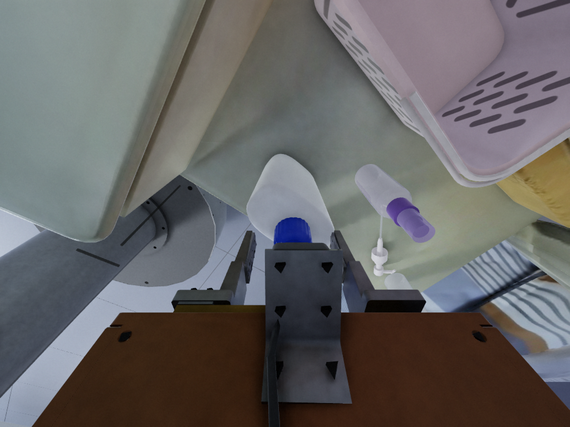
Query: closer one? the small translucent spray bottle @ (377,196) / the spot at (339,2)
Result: the spot at (339,2)
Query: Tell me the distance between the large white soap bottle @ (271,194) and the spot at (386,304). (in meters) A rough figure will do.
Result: 0.11 m
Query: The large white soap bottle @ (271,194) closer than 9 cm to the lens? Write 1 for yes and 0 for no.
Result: 0
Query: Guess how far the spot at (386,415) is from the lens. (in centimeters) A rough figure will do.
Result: 6 cm
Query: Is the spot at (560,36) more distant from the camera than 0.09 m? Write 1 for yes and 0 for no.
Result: 1
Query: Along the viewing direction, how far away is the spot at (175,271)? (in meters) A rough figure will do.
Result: 0.73 m
